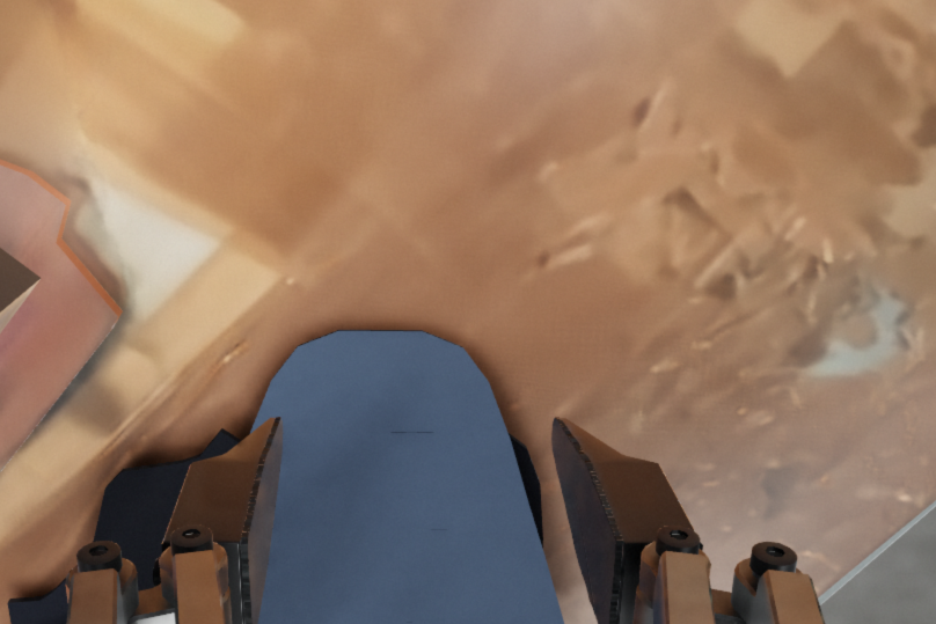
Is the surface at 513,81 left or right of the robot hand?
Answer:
Right.
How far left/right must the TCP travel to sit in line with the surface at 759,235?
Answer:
3.9 in to the right.
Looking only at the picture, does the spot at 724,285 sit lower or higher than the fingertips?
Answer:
Higher.
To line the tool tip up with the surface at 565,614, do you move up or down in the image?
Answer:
Down.
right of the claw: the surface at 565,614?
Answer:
Yes.
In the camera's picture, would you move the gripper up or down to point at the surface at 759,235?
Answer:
Up.
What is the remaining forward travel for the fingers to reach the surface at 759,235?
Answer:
3.2 in.
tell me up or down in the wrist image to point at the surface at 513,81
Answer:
Up.
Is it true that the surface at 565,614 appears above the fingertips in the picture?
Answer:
No.
